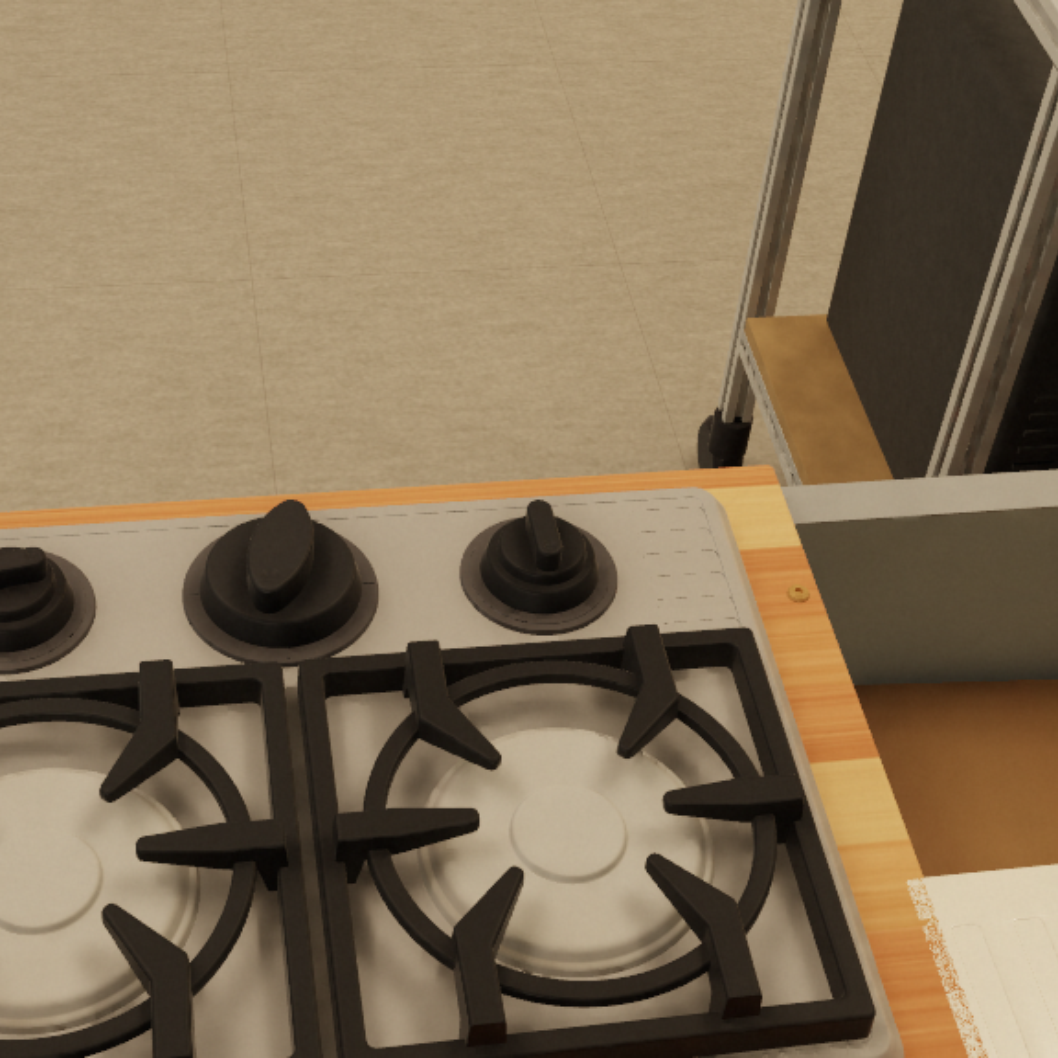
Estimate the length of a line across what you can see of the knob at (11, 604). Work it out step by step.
Physical size ≈ 3.0 cm
Endpoints: (11, 547), (11, 652)
Apparent size = 652 - 547 = 105 px
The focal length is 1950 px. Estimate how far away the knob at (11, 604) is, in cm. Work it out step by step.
Distance from the camera = focal length · physical size / apparent size = 1950 · 3.0 / 105 = 55.7 cm
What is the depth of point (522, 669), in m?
0.555
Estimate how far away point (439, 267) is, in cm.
158.2
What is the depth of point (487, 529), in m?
0.609
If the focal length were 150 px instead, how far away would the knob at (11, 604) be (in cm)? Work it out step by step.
Distance from the camera = focal length · physical size / apparent size = 150 · 3.0 / 105 = 4.3 cm
